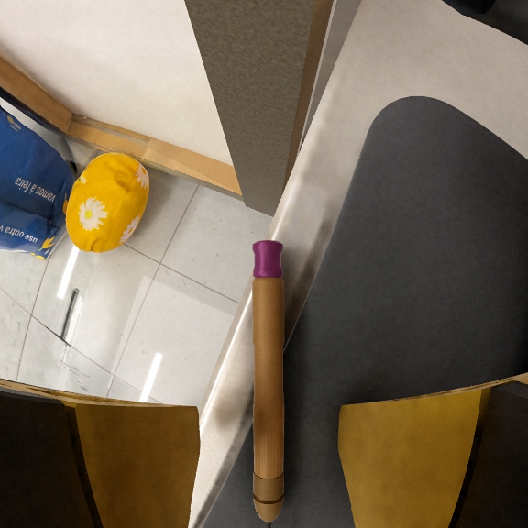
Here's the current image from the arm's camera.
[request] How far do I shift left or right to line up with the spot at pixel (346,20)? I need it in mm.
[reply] Best guess: 97 mm to the right.
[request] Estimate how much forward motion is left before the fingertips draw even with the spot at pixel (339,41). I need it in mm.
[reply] 196 mm from the fingertips.
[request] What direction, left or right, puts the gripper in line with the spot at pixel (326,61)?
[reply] My answer: right.
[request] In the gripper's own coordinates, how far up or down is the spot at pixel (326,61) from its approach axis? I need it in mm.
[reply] Should be 343 mm up.
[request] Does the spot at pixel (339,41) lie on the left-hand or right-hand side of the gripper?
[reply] Right, that's it.
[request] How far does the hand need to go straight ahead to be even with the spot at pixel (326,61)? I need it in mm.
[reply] Close to 244 mm.
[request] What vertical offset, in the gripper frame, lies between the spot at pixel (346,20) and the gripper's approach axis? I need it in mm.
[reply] Should be 336 mm up.
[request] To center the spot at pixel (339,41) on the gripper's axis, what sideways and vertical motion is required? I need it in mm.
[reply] Go 96 mm to the right and 338 mm up.
